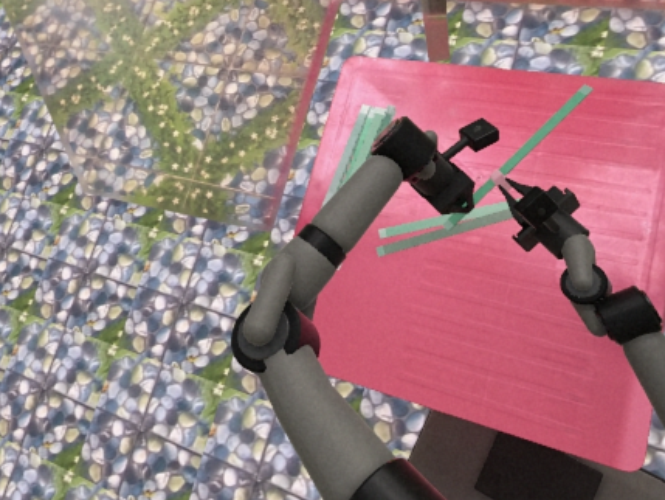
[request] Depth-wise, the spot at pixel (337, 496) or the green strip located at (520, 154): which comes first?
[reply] spot at pixel (337, 496)
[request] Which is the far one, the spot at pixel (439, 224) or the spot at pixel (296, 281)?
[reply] spot at pixel (439, 224)
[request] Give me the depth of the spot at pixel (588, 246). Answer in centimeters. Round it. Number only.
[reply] 78
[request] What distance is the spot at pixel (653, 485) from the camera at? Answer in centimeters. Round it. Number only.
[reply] 114
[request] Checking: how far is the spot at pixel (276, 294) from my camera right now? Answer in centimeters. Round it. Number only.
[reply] 61
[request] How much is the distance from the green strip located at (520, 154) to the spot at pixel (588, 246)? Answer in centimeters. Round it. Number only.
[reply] 19
